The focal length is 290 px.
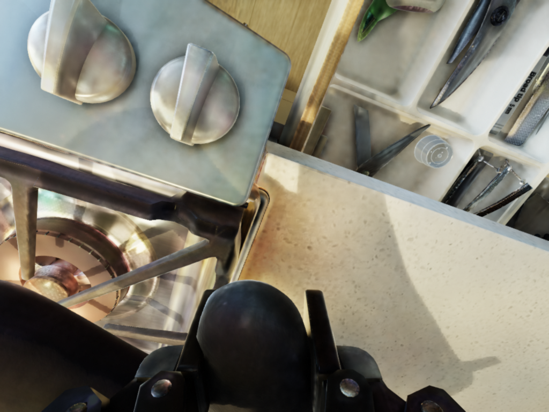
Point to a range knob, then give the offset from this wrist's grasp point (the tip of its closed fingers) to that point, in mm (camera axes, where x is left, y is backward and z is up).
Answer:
[195,99], offset (39, -40, 101)

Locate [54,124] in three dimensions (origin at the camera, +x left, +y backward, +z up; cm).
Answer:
(13.6, -18.1, 5.1)

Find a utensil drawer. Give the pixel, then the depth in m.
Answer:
[313,78], 0.276 m

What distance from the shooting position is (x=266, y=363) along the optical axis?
3.22 inches

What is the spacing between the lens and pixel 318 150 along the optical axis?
14.37 inches

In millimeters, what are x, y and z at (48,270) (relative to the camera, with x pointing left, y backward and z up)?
(203, -262, -58)

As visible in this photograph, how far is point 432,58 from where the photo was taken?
295 millimetres

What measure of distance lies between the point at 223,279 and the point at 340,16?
23.5 centimetres

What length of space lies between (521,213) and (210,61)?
46.7 centimetres

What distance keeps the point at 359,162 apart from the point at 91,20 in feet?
0.99

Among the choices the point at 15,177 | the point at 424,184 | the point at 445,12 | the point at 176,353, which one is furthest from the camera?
the point at 424,184

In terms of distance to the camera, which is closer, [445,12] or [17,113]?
[17,113]

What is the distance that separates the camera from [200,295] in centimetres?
28.6

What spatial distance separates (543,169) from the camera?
0.34 meters

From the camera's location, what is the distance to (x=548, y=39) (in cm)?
28.1

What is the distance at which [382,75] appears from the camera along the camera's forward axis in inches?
13.20

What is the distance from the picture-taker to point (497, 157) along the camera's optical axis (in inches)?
14.91

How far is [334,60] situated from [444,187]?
0.21 metres

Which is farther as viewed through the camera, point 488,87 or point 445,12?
point 488,87
